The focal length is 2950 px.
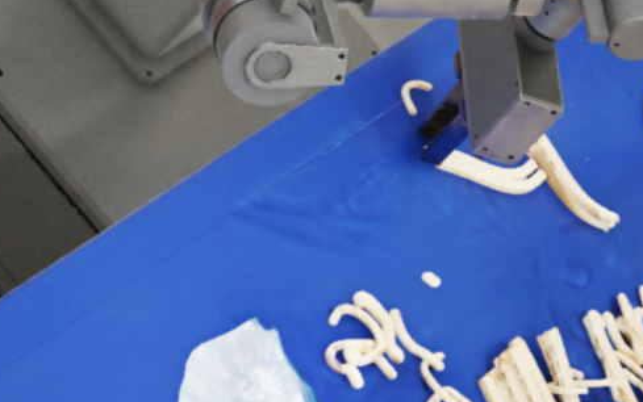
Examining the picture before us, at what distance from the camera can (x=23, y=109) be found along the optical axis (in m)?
2.88

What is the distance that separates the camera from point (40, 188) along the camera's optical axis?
2.89 metres

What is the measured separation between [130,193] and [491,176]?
0.41 m

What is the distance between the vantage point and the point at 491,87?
253.6cm

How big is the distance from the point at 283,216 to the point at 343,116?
0.16 m

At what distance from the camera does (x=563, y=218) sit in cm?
272.7

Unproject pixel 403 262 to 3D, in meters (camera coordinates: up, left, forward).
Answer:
(-0.053, -0.071, 2.561)

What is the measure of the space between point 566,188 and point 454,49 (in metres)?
0.17

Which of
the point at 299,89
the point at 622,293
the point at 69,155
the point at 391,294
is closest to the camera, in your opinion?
the point at 299,89

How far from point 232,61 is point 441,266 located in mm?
413

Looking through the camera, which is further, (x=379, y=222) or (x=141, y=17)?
(x=141, y=17)

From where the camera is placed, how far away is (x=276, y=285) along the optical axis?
245.1 centimetres

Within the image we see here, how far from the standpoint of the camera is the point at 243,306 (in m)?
2.42

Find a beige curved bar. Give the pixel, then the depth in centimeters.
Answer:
(530, 167), 272.3 centimeters

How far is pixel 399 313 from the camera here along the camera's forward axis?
2510 millimetres

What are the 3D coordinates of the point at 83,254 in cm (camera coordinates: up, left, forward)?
(-4.2, 18.9, 234.8)

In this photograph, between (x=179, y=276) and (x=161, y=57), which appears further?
(x=161, y=57)

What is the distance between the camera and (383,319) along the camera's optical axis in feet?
8.20
